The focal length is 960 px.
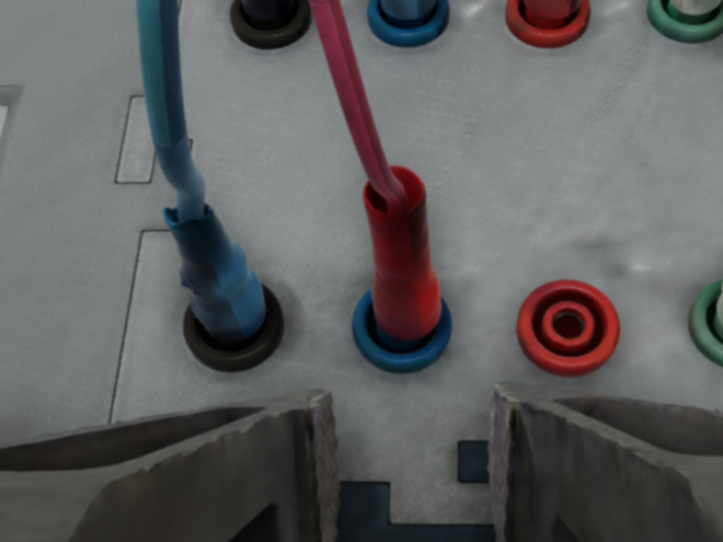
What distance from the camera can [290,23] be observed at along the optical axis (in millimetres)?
158

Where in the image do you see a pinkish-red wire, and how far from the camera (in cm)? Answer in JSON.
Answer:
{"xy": [330, 10], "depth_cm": 7.6}

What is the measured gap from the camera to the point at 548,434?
80 mm

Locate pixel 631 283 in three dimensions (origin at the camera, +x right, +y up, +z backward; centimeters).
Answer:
(3.8, -0.2, -13.3)

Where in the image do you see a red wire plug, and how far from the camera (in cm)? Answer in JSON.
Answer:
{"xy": [399, 284], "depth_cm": 11.6}

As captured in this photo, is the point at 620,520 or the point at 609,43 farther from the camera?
the point at 609,43

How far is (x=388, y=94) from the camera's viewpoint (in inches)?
6.00

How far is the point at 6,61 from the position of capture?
0.530ft

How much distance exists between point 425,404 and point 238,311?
27 millimetres

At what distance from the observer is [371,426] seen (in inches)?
4.98

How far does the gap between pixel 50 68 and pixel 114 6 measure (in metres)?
0.016

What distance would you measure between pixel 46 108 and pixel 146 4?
9.4 centimetres

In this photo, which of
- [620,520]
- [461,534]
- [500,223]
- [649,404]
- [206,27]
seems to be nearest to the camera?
[620,520]

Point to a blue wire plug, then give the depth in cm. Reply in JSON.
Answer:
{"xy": [233, 287], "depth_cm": 11.9}

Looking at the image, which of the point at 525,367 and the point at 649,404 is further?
the point at 525,367

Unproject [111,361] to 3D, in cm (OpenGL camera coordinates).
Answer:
(-3.4, -1.2, -13.4)

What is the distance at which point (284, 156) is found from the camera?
0.148 metres

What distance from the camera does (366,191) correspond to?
0.347 ft

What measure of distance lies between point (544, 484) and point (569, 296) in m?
0.051

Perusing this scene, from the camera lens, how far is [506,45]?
0.155 m
